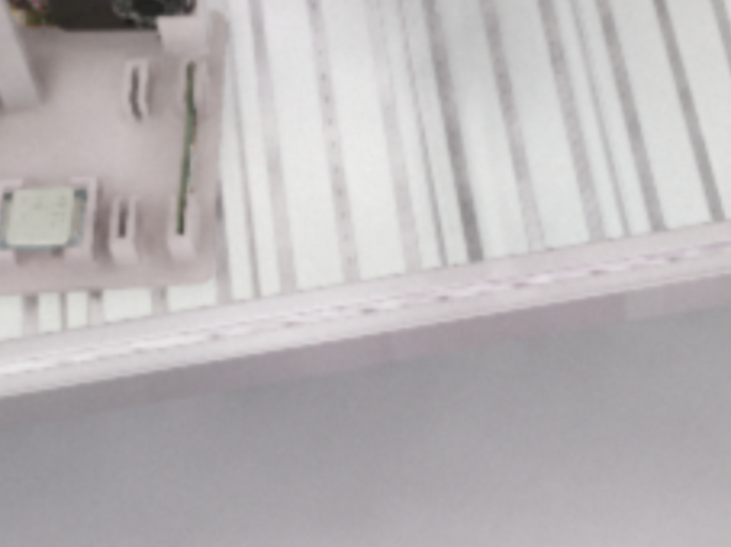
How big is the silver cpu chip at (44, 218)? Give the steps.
Physical size ~ 5.2 cm
Edge pixels: (0, 218), (83, 218)
Size in pixels = 83 - 0 = 83 px
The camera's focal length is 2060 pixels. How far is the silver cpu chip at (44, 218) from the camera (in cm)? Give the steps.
Distance from the camera = focal length * physical size / size in pixels = 2060 * 5.2 / 83 = 129.1 cm
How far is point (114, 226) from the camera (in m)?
1.293
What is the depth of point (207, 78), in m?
1.389
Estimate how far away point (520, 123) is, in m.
1.388
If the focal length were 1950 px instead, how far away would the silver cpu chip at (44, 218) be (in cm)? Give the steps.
Distance from the camera = focal length * physical size / size in pixels = 1950 * 5.2 / 83 = 122.2 cm
